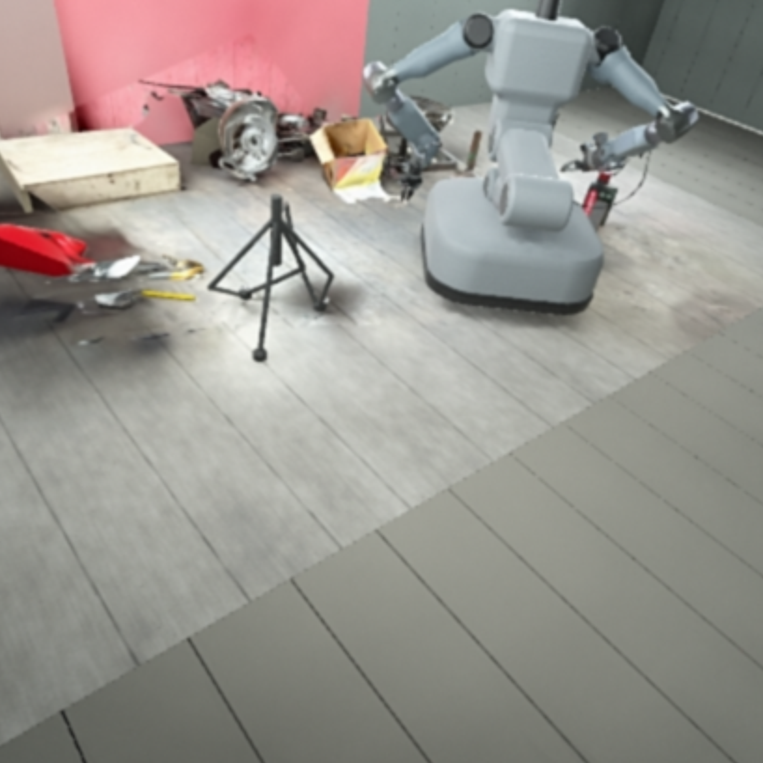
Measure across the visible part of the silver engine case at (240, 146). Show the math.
Actual size ≈ 31.0 cm
Opposite edges: (219, 165), (274, 117)
Apparent size = sqrt((274 - 219)^2 + (165 - 117)^2) = 73 px
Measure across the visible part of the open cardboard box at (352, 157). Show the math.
Actual size ≈ 33.2 cm
Opposite edges: (343, 121), (363, 199)
Apparent size = sqrt((363 - 343)^2 + (199 - 121)^2) = 81 px
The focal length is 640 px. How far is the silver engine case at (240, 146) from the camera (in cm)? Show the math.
Depth = focal length * actual size / apparent size = 640 * 31.0 / 73 = 271.8 cm
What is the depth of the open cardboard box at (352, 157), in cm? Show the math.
Depth = focal length * actual size / apparent size = 640 * 33.2 / 81 = 262.3 cm
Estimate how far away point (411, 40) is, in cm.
342.5
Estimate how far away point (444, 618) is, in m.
1.302
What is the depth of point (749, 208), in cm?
328.4
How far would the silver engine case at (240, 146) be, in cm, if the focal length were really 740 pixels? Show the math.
Depth = focal length * actual size / apparent size = 740 * 31.0 / 73 = 314.2 cm
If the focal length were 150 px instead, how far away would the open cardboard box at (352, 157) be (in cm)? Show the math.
Depth = focal length * actual size / apparent size = 150 * 33.2 / 81 = 61.5 cm
